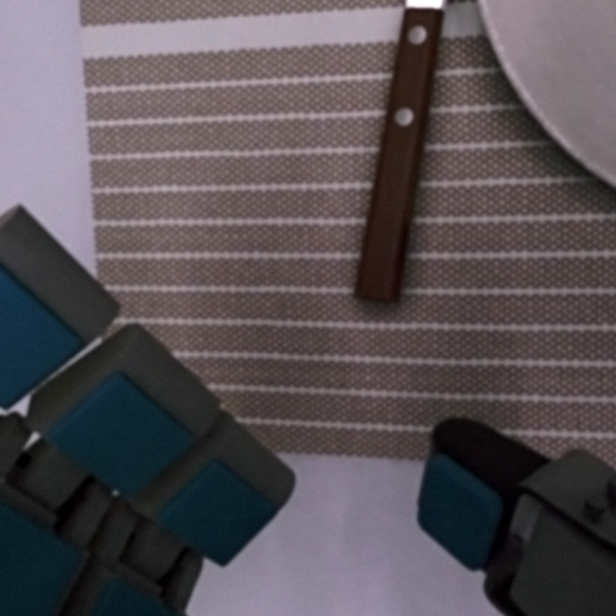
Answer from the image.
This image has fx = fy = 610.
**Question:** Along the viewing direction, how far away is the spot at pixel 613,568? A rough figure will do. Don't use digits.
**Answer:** four inches

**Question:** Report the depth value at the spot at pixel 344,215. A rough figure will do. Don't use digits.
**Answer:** nine inches

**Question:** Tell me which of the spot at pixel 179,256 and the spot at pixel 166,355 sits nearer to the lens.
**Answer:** the spot at pixel 166,355

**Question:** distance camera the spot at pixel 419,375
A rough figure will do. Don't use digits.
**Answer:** nine inches

